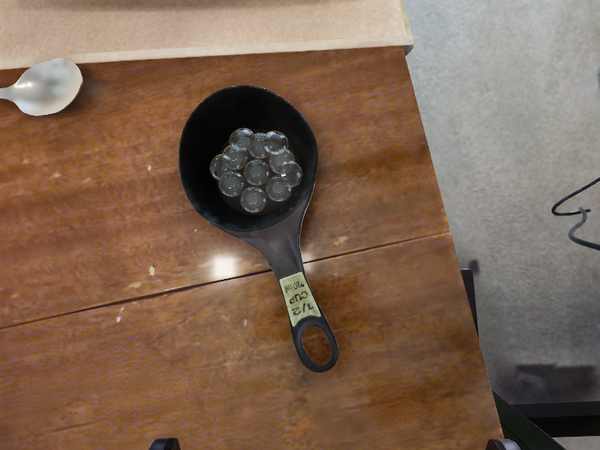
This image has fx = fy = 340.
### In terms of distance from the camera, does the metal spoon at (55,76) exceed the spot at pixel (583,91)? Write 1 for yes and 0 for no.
0

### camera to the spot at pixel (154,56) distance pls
24.4 cm

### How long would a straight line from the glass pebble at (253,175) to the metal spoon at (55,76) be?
16.1 cm

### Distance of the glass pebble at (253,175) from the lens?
22.5 cm

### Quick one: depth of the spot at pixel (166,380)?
22.7 cm

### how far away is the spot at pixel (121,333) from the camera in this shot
23.1 cm

